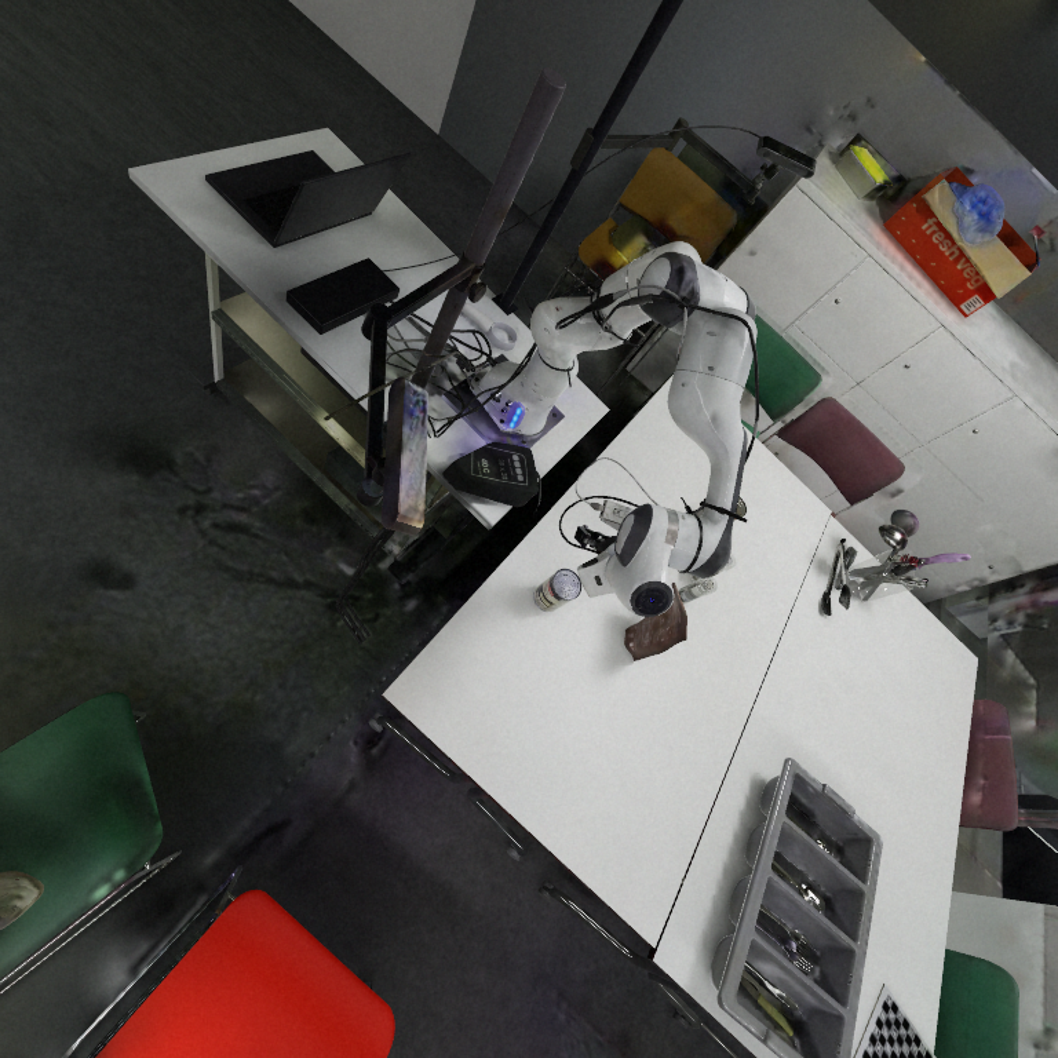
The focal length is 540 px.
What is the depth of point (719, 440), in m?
0.846
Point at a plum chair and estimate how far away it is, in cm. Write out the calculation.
Location: (834, 434)
Edges: (797, 416), (873, 495)
Size in pixels = √((873 - 797)² + (495 - 416)²) = 110 px
Physical size ≈ 47.5 cm
Distance = focal length · physical size / size in pixels = 540 · 47.5 / 110 = 233.2 cm
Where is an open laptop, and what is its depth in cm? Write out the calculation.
Location: (294, 208)
Edges: (237, 211), (397, 174)
Size in pixels = √((397 - 237)² + (211 - 174)²) = 164 px
Physical size ≈ 41.2 cm
Distance = focal length · physical size / size in pixels = 540 · 41.2 / 164 = 135.7 cm
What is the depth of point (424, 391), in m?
0.604
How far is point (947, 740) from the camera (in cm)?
171.4
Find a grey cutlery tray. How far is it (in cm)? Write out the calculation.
Location: (847, 907)
Edges: (730, 899), (871, 921)
Size in pixels = √((871 - 730)² + (921 - 899)²) = 143 px
Physical size ≈ 33.0 cm
Distance = focal length · physical size / size in pixels = 540 · 33.0 / 143 = 124.6 cm
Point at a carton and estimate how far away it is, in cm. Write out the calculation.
Location: (940, 225)
Edges: (926, 186), (1015, 286)
Size in pixels = √((1015 - 926)² + (286 - 186)²) = 134 px
Physical size ≈ 48.2 cm
Distance = focal length · physical size / size in pixels = 540 · 48.2 / 134 = 194.2 cm
